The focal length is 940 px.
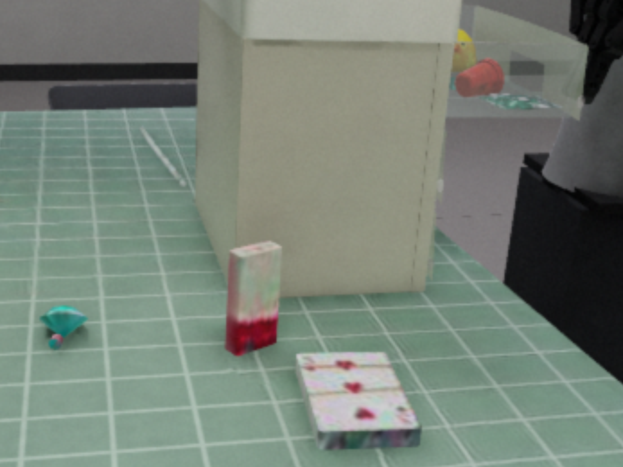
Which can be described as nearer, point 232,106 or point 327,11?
point 327,11

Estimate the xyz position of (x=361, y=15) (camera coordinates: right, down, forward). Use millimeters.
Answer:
(33, -145, 629)

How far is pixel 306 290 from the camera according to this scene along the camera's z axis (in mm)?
696

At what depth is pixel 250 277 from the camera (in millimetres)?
593

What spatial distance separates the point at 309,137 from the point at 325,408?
8.06 inches

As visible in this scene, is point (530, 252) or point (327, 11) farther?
point (530, 252)

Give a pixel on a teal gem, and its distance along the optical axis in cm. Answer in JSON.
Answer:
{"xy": [70, 320], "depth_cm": 61.0}

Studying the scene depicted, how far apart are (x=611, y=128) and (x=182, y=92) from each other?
59.86 inches

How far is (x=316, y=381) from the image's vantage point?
1.839ft

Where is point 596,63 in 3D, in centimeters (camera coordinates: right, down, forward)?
(21.4, -12.7, 71.5)

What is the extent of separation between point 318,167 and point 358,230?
0.059 m

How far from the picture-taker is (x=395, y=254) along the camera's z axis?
70.4 cm

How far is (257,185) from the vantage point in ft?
2.155

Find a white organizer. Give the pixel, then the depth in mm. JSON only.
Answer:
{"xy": [349, 182], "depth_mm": 673}

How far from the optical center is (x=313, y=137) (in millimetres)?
654

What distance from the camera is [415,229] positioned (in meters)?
0.700

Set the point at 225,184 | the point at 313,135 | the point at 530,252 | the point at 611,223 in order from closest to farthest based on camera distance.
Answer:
1. the point at 313,135
2. the point at 225,184
3. the point at 611,223
4. the point at 530,252

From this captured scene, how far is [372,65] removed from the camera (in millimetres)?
646

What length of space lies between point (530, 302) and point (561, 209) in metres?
0.125
